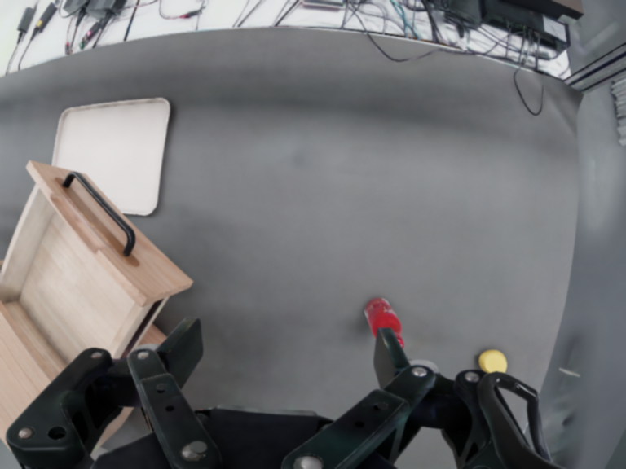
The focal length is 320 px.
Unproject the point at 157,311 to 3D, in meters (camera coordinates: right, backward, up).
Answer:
(-0.234, -0.431, -0.116)

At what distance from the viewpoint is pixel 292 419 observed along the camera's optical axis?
0.257ft

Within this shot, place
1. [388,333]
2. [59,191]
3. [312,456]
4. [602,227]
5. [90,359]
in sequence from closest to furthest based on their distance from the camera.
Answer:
[312,456]
[90,359]
[388,333]
[59,191]
[602,227]

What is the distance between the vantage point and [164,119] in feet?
2.041

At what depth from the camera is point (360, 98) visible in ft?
1.967

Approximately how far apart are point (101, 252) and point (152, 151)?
0.372m

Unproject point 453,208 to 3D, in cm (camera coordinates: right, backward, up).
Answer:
(28.5, -60.0, 5.2)

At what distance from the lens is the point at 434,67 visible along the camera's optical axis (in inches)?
23.08

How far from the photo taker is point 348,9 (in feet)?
1.948

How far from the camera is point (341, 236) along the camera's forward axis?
616 millimetres

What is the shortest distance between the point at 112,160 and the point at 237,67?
0.364m

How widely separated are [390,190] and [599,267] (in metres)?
1.620

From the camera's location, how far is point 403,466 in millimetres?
635

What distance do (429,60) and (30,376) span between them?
0.950 meters

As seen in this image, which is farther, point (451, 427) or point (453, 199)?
point (453, 199)

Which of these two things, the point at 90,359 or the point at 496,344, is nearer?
the point at 90,359

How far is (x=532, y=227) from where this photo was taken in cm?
59.1

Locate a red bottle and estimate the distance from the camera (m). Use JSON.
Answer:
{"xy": [384, 314], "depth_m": 0.511}
